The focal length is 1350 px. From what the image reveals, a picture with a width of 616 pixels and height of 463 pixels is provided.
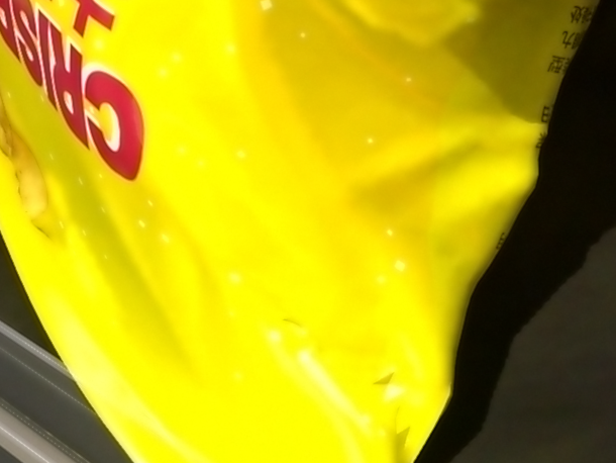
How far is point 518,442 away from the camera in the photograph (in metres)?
0.282

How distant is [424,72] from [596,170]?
0.313ft

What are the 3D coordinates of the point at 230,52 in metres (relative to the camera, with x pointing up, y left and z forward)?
(0.032, 0.014, 0.246)

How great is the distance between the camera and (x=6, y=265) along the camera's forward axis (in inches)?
14.41

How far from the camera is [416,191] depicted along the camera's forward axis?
26.7cm

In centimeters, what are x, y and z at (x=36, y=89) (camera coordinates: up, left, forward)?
(3.0, 5.8, 29.8)

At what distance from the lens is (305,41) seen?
0.819ft

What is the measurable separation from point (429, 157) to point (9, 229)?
0.491 ft

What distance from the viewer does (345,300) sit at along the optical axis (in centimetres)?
26.5

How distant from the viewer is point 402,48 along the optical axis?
25.6cm

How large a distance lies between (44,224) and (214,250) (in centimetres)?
9.2

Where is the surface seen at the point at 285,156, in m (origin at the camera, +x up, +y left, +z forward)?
(0.014, 0.004, 0.254)

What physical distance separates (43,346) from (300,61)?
125 millimetres

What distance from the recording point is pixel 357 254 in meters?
0.262

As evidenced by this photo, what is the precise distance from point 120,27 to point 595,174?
139mm

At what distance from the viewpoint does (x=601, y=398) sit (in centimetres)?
28.6

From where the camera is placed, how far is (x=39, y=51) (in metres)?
0.284

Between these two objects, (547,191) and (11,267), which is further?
(11,267)

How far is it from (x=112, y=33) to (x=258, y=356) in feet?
0.225
